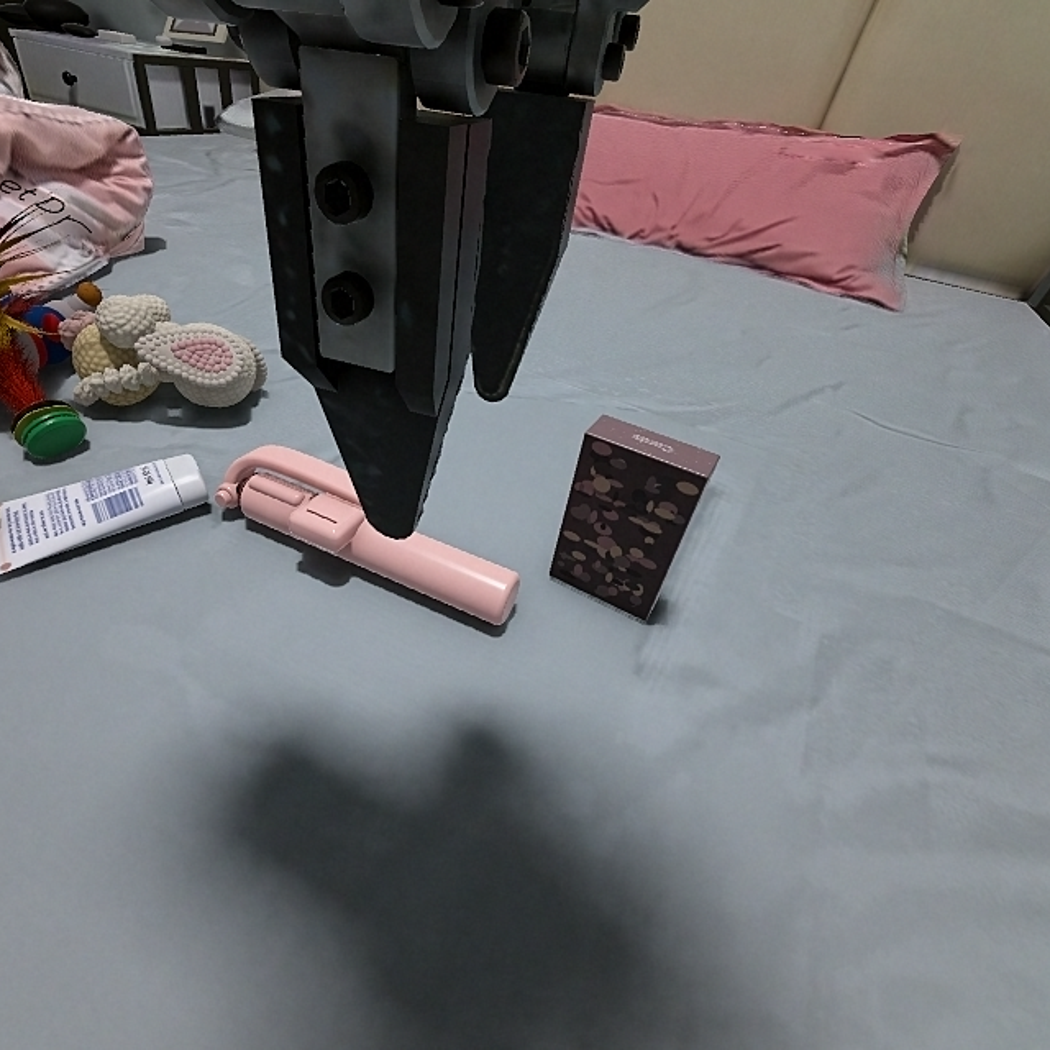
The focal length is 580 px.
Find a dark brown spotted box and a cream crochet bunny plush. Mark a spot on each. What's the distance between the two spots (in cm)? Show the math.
Dark brown spotted box: at (622, 525), depth ≈ 26.8 cm
Cream crochet bunny plush: at (120, 351), depth ≈ 38.0 cm
Offset across the image ≈ 32.1 cm
Depth offset = 38.0 - 26.8 = 11.2 cm
Straight-line distance = √(offset across the image² + depth offset²) = √(32.1² + 11.2²) = 34.0 cm
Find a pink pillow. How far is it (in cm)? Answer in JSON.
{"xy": [748, 200], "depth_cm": 94.1}
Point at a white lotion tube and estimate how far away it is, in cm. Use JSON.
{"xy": [79, 511], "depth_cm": 29.5}
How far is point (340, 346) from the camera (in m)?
0.067
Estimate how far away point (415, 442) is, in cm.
7.9
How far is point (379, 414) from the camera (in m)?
0.077
